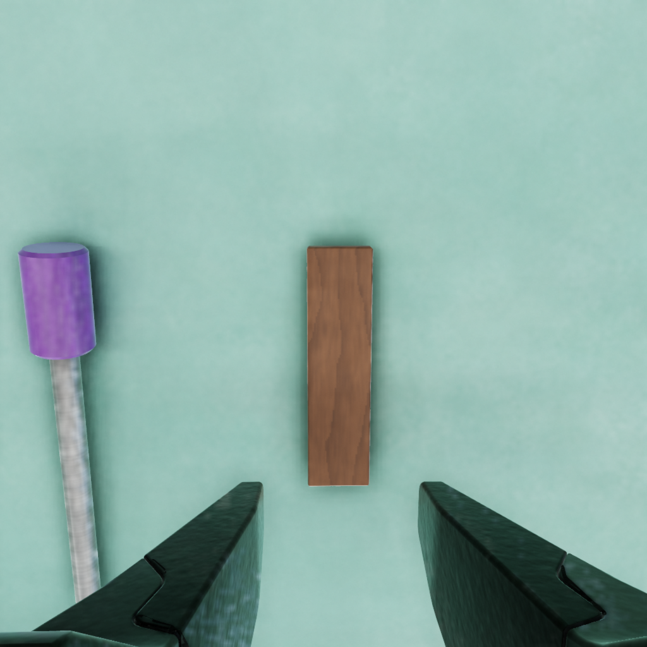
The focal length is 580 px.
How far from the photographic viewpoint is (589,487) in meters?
0.14

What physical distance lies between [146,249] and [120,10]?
0.05 meters

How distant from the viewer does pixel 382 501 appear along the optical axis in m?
0.14

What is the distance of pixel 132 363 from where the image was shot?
0.13 meters

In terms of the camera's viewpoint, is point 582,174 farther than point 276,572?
No

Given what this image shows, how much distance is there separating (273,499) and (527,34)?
4.61 inches

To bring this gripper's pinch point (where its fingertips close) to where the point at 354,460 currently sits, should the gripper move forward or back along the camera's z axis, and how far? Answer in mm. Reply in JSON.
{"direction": "forward", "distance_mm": 22}

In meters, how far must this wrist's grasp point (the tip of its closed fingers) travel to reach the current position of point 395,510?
0.04

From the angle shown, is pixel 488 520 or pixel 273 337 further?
pixel 273 337

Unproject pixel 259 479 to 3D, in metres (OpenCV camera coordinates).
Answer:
(-0.016, 0.038, 0.142)

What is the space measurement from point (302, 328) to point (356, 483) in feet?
0.12

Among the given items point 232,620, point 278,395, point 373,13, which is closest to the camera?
point 232,620

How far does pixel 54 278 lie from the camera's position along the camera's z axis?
112 millimetres

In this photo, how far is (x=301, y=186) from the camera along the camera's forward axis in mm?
122

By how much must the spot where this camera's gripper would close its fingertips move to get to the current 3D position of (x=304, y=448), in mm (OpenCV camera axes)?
(-8, -6, 31)

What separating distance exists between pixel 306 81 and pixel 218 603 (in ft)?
0.31

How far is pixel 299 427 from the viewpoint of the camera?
138 millimetres

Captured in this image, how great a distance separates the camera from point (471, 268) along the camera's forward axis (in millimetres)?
128

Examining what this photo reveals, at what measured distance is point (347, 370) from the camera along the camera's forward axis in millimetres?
127

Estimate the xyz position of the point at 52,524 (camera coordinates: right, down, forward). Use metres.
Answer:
(-0.067, 0.050, 0.144)

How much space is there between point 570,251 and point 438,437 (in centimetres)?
5.2

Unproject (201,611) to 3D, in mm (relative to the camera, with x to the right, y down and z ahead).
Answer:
(-13, 31, 63)

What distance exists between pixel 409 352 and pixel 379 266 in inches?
0.85

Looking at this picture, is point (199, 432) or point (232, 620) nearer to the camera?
point (232, 620)

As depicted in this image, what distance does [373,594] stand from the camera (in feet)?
0.50

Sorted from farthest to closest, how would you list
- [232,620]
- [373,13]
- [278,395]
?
[278,395] → [373,13] → [232,620]

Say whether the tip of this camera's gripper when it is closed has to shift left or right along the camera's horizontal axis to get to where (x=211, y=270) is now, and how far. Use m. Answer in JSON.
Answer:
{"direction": "left", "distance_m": 0.028}
